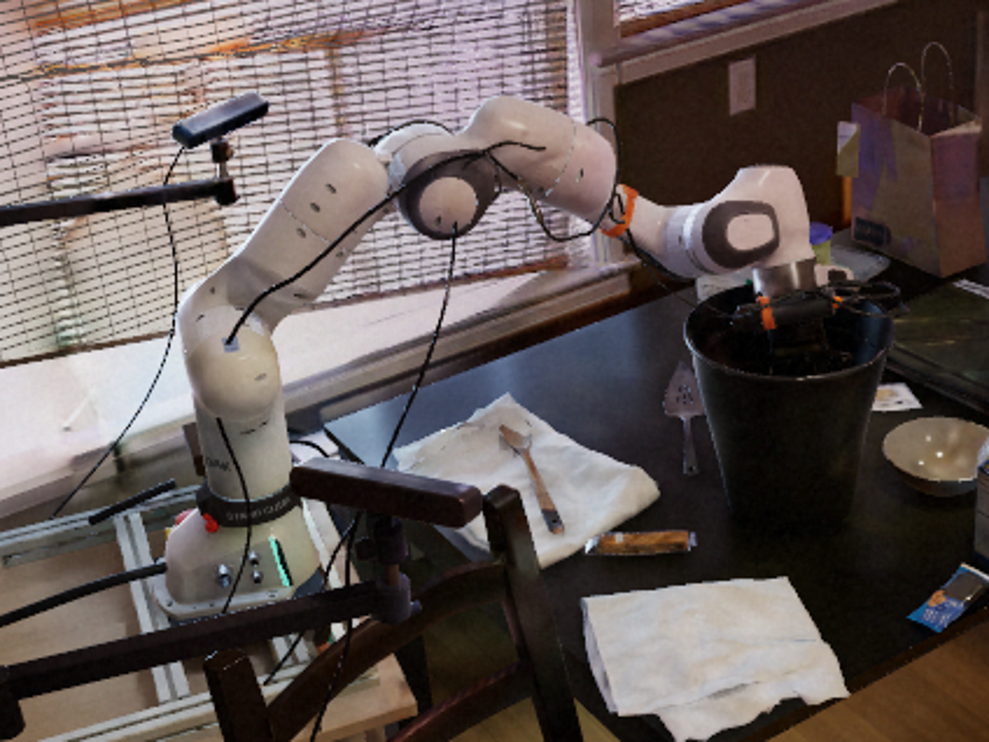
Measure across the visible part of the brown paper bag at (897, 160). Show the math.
Actual span ~ 23.8 cm
Opposite edges: (837, 163), (979, 158)
Apparent span = sqrt((979 - 837)**2 + (163 - 158)**2) = 142 px
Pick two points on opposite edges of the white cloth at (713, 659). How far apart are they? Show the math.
Actual span ~ 28.3 cm
Opposite edges: (595, 675), (827, 645)
Apparent span = sqrt((827 - 595)**2 + (675 - 645)**2) = 234 px
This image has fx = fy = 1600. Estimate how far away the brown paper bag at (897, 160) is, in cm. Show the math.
Depth = focal length * actual span / apparent span = 1600 * 23.8 / 142 = 268.2 cm
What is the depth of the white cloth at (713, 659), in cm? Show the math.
Depth = focal length * actual span / apparent span = 1600 * 28.3 / 234 = 193.5 cm
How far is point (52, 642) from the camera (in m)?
2.100
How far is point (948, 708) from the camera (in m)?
2.963
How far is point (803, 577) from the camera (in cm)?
209.7
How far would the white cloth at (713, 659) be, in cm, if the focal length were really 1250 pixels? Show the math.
Depth = focal length * actual span / apparent span = 1250 * 28.3 / 234 = 151.2 cm
